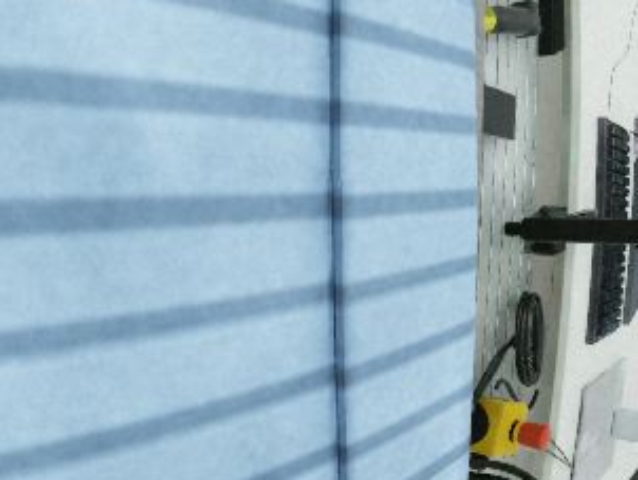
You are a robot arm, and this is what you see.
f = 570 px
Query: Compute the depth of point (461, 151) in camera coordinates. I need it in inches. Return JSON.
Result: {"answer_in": 8.1}
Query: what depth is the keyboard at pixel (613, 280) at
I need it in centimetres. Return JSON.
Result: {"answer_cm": 83.0}
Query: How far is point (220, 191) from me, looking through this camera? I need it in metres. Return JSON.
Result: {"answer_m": 0.140}
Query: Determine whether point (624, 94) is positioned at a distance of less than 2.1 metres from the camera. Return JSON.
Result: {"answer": true}
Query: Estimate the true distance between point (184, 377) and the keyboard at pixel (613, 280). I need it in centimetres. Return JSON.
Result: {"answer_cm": 85.8}
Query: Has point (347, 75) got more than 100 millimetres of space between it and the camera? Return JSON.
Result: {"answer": true}
